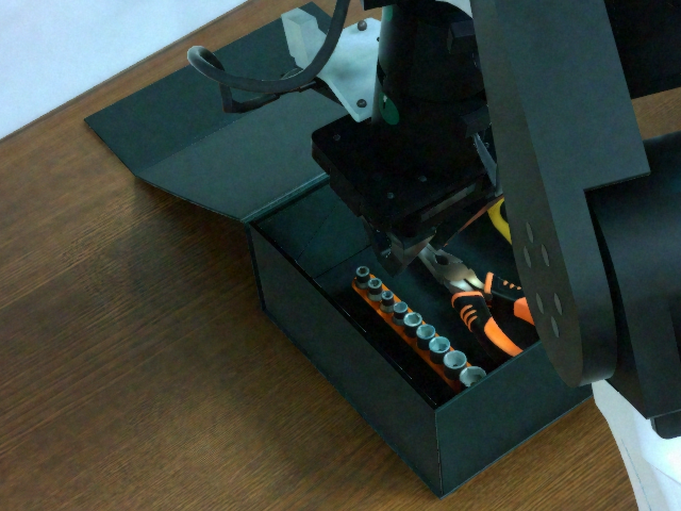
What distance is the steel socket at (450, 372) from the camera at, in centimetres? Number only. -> 84.7
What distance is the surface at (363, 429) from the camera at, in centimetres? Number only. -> 85.5
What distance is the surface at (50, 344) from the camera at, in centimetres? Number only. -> 92.7
